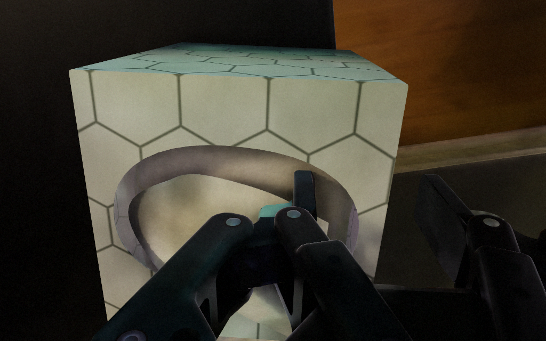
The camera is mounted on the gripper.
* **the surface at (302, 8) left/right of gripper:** left
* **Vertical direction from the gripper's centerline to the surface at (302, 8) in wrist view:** up
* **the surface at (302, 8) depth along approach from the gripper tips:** 100 millimetres
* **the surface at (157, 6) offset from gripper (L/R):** 114 millimetres to the left
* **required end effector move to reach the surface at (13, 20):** 207 millimetres to the left, 65 millimetres up and 99 millimetres forward
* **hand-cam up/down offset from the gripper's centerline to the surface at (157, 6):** 74 millimetres up
